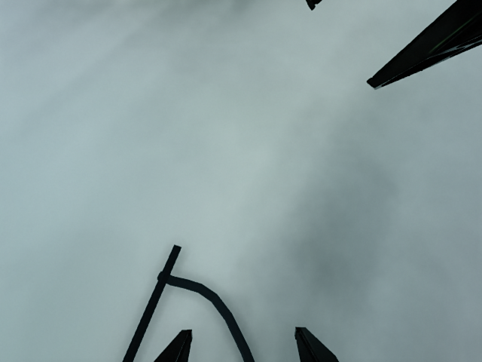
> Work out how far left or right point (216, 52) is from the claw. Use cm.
3.0 left
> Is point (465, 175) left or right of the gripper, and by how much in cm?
18.3 right
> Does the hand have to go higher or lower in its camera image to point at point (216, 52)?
up
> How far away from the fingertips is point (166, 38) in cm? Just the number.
28.6
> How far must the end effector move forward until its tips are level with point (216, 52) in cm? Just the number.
15.9
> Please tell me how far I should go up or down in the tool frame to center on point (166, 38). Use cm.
20.9 up
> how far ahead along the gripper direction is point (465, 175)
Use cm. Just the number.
7.8
